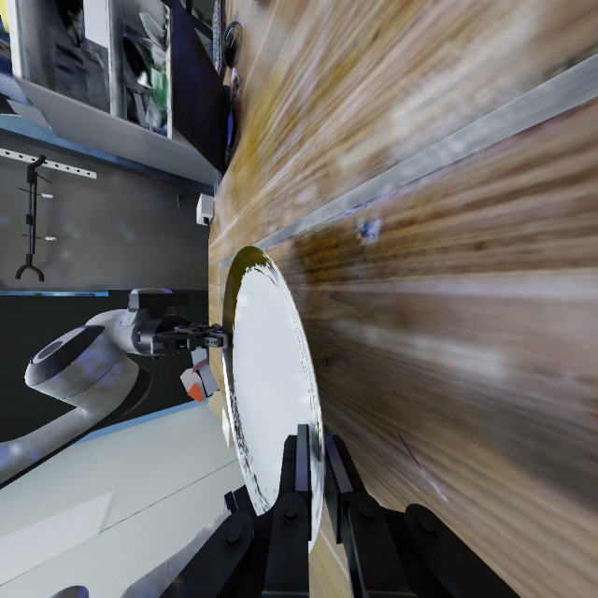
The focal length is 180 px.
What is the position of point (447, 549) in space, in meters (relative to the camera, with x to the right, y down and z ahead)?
(0.045, 0.076, 0.054)

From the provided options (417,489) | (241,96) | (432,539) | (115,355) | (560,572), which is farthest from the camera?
(241,96)

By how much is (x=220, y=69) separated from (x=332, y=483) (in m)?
1.123

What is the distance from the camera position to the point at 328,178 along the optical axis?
186 mm

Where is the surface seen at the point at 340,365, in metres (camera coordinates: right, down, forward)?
(0.041, 0.066, 0.177)

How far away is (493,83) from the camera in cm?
9.0

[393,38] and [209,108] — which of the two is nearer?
[393,38]

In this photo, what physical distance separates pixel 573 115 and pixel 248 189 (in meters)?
0.413

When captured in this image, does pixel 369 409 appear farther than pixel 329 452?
Yes

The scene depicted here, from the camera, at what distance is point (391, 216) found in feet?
0.436

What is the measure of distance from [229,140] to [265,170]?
448 millimetres

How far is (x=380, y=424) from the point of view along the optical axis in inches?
5.63

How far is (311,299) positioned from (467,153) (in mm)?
160

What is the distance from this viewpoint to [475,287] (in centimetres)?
9.7

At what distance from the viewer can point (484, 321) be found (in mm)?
94

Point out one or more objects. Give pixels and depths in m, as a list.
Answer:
- black computer mouse (229, 41): 0.508 m
- white box (204, 203): 0.664 m
- black laptop (207, 90): 0.533 m

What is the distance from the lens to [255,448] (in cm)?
20.6

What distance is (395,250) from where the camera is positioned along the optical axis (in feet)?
0.430
